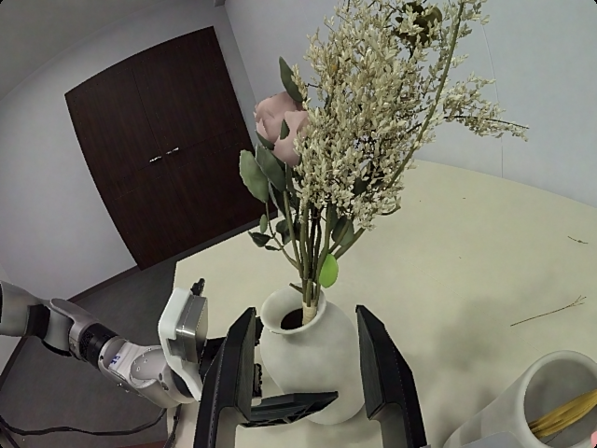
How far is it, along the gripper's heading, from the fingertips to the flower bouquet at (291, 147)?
Looks like 6.9 centimeters.
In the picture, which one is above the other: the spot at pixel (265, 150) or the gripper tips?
The spot at pixel (265, 150) appears above the gripper tips in the picture.
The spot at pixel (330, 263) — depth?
Maybe 13.8 centimeters.
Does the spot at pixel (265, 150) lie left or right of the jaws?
Left, no doubt.
